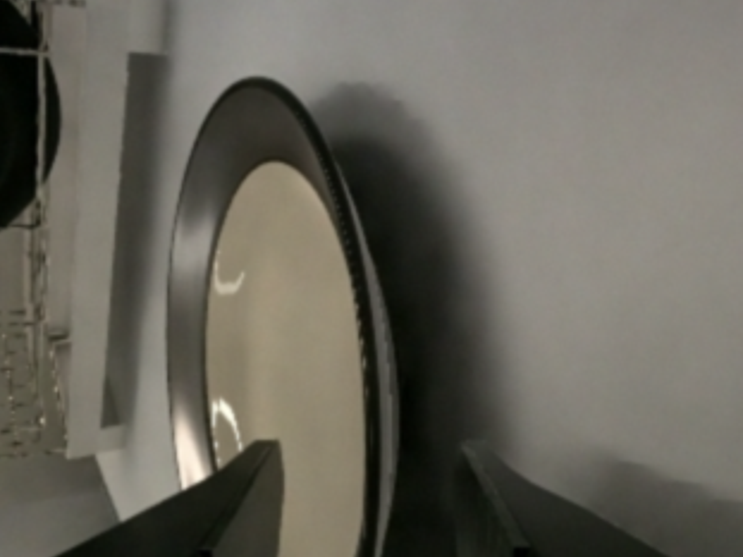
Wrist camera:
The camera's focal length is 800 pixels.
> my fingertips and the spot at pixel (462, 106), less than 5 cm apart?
No.
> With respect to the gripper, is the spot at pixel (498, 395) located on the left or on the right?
Right.
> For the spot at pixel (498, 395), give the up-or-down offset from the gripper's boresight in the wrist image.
Up 1.8 cm.
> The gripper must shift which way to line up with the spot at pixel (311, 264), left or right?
Left.
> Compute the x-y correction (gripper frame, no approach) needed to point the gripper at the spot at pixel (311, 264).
Left 2.0 cm; up 4.9 cm.
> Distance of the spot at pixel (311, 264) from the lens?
29.3 cm.
